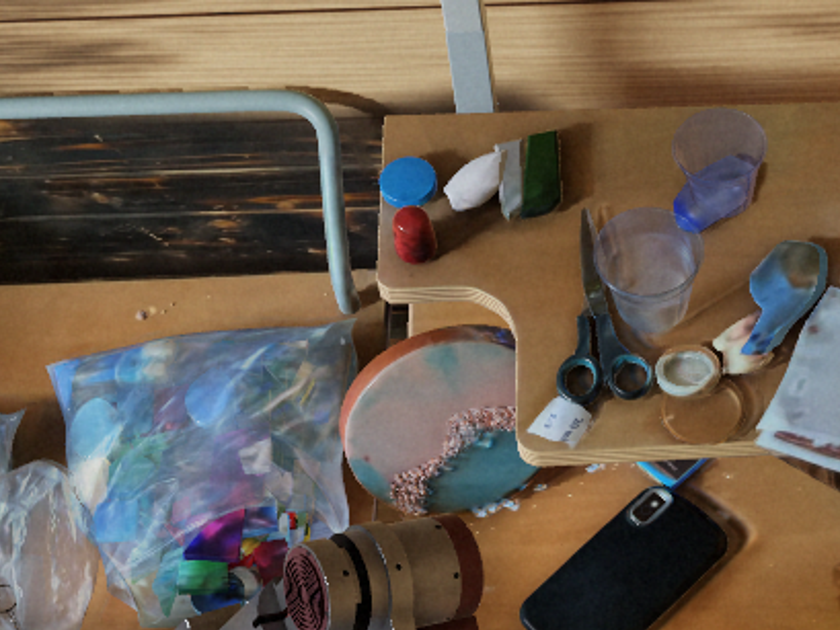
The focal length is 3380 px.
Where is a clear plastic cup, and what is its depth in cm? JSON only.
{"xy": [643, 294], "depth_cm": 240.5}
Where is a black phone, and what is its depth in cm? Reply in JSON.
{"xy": [594, 592], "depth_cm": 245.1}
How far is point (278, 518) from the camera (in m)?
2.557
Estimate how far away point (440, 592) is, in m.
2.039
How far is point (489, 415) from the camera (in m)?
2.451
